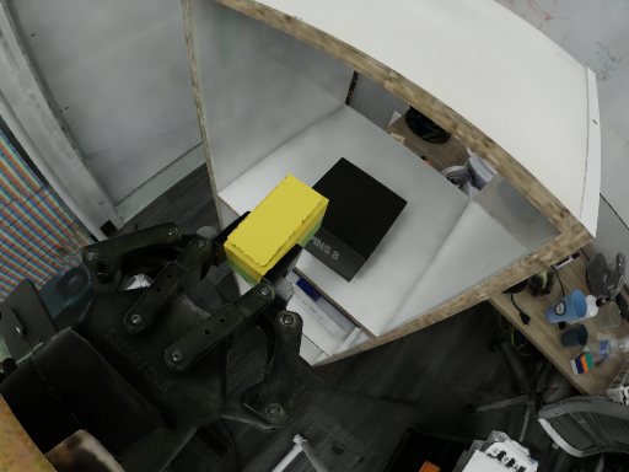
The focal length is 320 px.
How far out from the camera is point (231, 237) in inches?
6.87

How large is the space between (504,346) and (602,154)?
42.41 inches

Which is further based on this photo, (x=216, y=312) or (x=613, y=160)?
(x=613, y=160)

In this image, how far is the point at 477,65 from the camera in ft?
0.504

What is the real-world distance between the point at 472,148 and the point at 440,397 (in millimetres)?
1600

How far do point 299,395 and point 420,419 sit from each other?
24.01 inches

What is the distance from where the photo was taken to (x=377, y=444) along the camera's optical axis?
1239 mm

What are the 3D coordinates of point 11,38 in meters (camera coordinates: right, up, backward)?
(-0.871, 0.567, -0.488)

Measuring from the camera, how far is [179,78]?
132.7 cm

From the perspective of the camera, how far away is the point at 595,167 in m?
0.133

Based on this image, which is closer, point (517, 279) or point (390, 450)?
point (517, 279)

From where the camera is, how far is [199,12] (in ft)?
0.662

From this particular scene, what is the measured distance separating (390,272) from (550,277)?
87.1 cm

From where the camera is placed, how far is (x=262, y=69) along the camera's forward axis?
317mm

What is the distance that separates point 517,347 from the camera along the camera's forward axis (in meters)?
1.535

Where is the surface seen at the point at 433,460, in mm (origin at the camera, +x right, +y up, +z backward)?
(463, -875, -972)

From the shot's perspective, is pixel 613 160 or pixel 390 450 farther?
pixel 390 450
